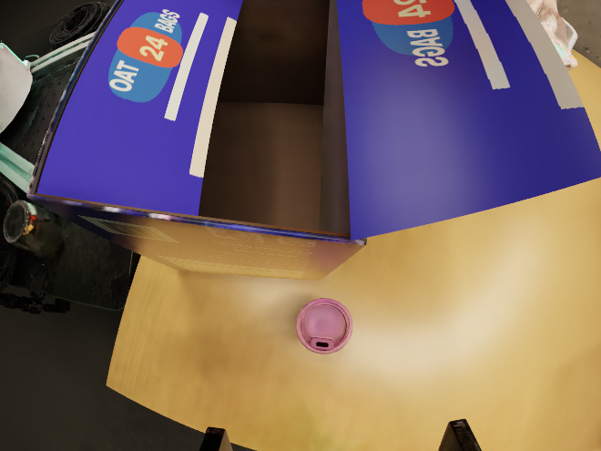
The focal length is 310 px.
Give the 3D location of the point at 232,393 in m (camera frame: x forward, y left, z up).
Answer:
(0.299, 0.075, -0.181)

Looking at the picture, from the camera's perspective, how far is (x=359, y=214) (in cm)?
10.9

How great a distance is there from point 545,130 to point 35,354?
65.73 inches

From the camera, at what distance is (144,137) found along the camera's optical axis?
16.0 cm

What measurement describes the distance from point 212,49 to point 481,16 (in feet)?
0.60

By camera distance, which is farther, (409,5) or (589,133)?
(409,5)

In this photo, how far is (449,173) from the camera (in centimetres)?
10.2

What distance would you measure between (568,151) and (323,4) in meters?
0.26

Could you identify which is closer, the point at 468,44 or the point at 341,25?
the point at 468,44

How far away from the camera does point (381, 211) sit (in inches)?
4.22

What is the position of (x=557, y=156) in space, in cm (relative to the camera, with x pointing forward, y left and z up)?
(7.9, -8.8, 2.3)

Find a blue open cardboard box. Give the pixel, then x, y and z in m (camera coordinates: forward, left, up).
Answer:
(244, 70), at (0.332, 0.068, 0.181)

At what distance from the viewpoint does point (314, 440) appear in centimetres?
28.4

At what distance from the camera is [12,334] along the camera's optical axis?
3.182 ft

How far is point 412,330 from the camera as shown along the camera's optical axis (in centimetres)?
31.8

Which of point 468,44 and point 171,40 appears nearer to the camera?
point 468,44

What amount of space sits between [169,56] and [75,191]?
0.11 m

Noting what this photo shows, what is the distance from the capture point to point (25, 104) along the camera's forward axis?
0.40m
